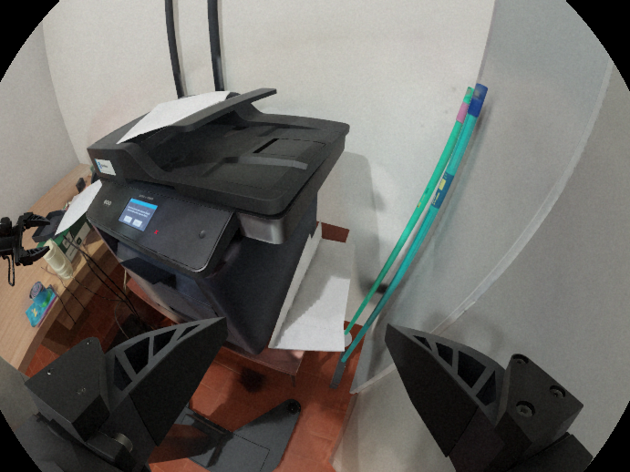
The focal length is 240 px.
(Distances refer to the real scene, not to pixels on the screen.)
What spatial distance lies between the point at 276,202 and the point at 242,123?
1.144 feet

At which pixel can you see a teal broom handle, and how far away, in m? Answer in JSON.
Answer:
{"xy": [435, 207], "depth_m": 0.510}

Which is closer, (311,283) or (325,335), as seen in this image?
(325,335)

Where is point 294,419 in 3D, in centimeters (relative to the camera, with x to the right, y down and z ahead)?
(-10.1, 89.1, 94.3)

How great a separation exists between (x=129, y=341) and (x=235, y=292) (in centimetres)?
28.3

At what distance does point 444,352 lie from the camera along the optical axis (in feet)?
0.252

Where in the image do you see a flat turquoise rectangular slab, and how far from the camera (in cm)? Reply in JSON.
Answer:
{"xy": [53, 301], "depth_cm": 49.5}

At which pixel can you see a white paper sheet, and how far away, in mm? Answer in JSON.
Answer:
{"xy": [87, 199], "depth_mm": 655}

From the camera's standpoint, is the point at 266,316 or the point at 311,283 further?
the point at 311,283

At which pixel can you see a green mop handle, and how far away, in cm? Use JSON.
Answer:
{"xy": [395, 251], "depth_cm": 71.3}

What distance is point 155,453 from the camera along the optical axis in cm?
39.5

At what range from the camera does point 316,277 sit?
26.51 inches

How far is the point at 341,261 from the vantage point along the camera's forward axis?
71.7cm

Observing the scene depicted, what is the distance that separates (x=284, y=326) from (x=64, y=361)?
1.845 ft

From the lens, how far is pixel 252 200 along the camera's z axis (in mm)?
278

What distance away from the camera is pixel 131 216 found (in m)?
0.319

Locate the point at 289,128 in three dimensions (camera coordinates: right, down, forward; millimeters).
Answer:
(-54, -231, 487)

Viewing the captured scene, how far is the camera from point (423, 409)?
66mm

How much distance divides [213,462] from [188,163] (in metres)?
1.276

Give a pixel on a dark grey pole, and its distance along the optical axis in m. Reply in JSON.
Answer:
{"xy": [217, 80], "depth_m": 0.598}

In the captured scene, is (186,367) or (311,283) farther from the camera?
(311,283)

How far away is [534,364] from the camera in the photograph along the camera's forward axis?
0.148 feet
